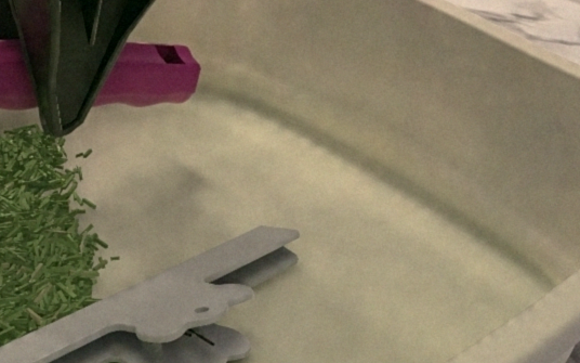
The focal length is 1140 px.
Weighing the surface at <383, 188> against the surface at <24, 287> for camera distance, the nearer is the surface at <24, 287>.
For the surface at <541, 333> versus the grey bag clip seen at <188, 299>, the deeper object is the grey bag clip seen at <188, 299>.
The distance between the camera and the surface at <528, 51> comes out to 418 millimetres.
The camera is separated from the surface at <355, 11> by 468 millimetres.
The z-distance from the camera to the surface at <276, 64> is 504 millimetres.
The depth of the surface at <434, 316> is 409 millimetres.
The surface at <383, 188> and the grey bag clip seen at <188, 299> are 142 millimetres apart.
